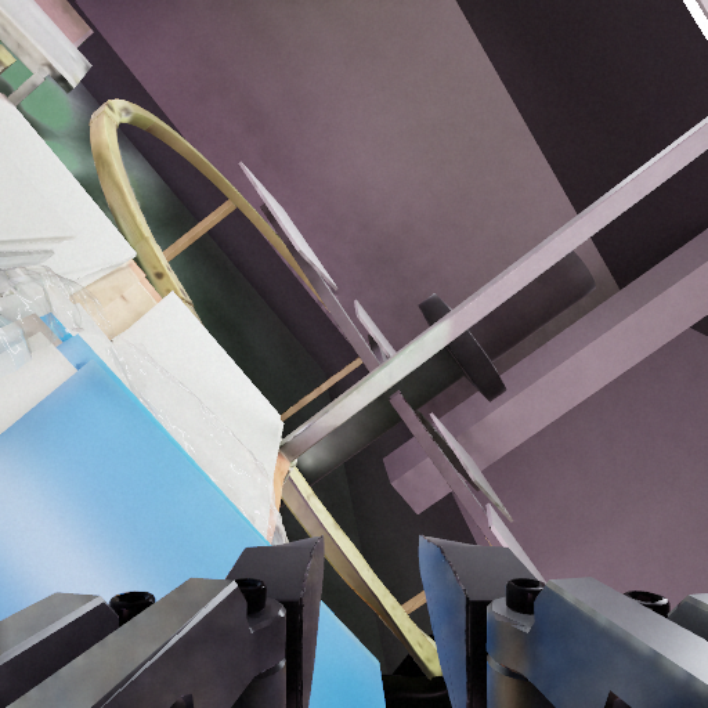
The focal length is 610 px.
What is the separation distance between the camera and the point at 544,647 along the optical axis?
0.214 feet

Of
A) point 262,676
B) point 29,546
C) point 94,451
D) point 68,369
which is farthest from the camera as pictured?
point 68,369

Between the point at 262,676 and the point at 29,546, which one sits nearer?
the point at 262,676

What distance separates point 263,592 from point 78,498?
11.48 inches

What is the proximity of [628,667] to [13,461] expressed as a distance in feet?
1.04

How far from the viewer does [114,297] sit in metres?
0.72

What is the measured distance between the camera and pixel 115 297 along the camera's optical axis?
2.370 ft

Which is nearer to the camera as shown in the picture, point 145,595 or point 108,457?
point 145,595

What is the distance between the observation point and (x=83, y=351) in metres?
0.44

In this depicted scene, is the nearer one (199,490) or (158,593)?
(158,593)

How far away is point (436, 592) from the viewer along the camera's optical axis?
11.1 cm

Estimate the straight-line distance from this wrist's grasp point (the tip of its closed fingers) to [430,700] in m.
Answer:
1.13

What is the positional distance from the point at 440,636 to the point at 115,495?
0.30m

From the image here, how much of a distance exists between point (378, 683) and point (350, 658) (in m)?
0.04

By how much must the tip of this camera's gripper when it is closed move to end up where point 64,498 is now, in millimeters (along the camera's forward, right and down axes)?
(176, -156, 30)

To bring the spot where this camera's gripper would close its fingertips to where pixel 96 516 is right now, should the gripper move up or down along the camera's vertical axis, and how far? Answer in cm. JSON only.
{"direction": "down", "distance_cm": 4.3}

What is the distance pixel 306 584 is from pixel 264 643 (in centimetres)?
1.7

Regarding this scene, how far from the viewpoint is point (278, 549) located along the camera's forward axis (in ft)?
0.35

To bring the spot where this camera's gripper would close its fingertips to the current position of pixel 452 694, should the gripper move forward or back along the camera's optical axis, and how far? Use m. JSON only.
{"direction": "back", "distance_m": 0.049}

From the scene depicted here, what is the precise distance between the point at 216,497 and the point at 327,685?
6.13 inches

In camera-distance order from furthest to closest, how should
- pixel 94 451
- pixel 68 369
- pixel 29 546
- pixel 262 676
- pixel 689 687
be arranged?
pixel 68 369
pixel 94 451
pixel 29 546
pixel 262 676
pixel 689 687

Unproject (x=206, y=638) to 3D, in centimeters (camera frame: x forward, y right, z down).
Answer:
(5.7, -1.4, 2.7)

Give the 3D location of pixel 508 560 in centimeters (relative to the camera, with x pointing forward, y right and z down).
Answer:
(9.9, 2.5, 3.4)

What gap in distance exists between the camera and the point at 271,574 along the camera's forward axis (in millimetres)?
92

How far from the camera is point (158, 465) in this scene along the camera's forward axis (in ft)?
1.38

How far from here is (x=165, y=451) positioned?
0.44 meters

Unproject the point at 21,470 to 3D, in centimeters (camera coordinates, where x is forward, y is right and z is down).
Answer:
(30.3, -16.6, 5.8)
